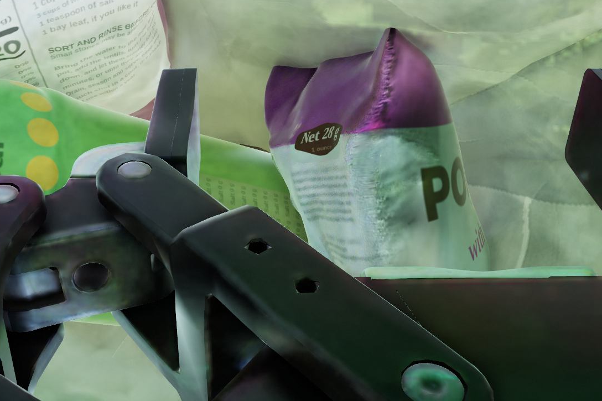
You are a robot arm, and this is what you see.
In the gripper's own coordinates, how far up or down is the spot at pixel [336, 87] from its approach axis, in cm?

2.1 cm down

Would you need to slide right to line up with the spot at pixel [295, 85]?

No

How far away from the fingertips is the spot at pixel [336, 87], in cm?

5.1 cm

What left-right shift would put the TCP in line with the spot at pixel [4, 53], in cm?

9.2 cm left

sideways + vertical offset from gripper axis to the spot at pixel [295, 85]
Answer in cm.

1.2 cm left and 3.2 cm down

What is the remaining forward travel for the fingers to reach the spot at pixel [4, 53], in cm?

4.4 cm

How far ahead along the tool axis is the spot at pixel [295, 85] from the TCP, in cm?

7.4 cm

